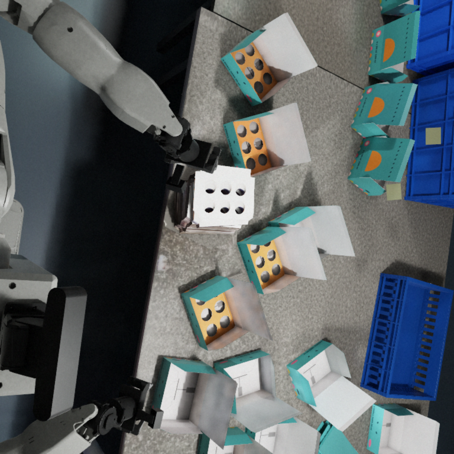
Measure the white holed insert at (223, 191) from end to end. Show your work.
Actual size ≈ 16.1 cm
Endpoints: (222, 218), (225, 166)
Size in pixels = √((225 - 222)² + (218 - 166)²) = 52 px
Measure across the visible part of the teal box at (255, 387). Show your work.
Actual size ≈ 26.0 cm
Endpoints: (242, 354), (271, 426)
Size in pixels = √((271 - 242)² + (426 - 354)²) = 78 px
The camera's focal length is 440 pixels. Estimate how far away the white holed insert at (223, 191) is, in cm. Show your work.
Depth = focal length × actual size / size in pixels = 440 × 16.1 / 52 = 136.2 cm
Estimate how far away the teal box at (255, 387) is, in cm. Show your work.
Depth = focal length × actual size / size in pixels = 440 × 26.0 / 78 = 146.7 cm
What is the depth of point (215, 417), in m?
1.333
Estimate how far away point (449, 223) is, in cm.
220.6
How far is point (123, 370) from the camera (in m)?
1.978
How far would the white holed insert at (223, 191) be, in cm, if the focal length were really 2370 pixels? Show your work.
Depth = focal length × actual size / size in pixels = 2370 × 16.1 / 52 = 733.8 cm
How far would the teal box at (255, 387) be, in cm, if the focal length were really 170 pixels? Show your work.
Depth = focal length × actual size / size in pixels = 170 × 26.0 / 78 = 56.7 cm
